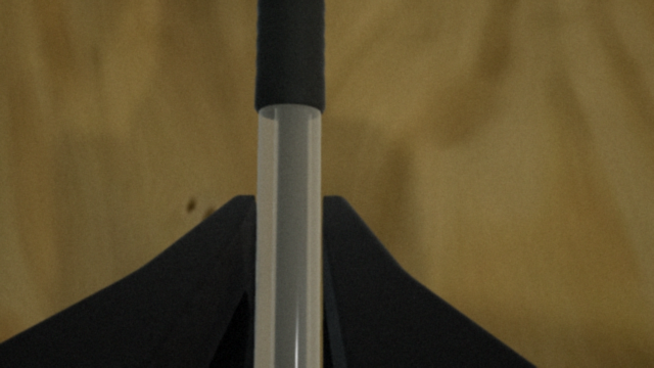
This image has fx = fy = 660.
- Would you say the clear pen @ <285, 132> sits under 5 cm away from the camera? Return a boolean.
- false
- How far does the clear pen @ <285, 132> sit from point <28, 93>?
- 17.5 cm
- Okay, point <107, 360> versus point <28, 93>: which one's closer to the camera?
- point <107, 360>
- Range to point <392, 125>?
- 17.9 cm
- Estimate how far from the lens point <384, 153> is.
- 17.9 cm
- Is it point <131, 161> or point <602, 77> that's closer to the camera?
- point <602, 77>
- Along the viewing direction, how far away is point <401, 66>?
- 18.2 cm
